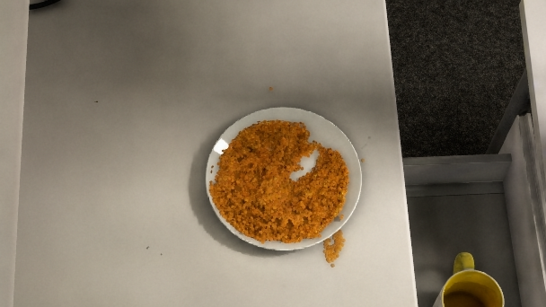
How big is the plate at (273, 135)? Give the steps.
Physical span: about 18.8 cm
Edge pixels: (205, 178), (361, 178)
Span in the image = 361 - 205 = 156 px
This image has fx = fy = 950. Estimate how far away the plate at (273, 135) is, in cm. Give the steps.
Distance from the camera = focal length * physical span / span in the image = 950 * 18.8 / 156 = 114.5 cm
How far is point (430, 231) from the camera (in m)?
1.37
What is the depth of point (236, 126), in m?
1.18
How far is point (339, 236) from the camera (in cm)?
114.8
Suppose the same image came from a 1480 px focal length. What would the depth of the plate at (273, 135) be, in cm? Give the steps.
Distance from the camera = focal length * physical span / span in the image = 1480 * 18.8 / 156 = 178.4 cm
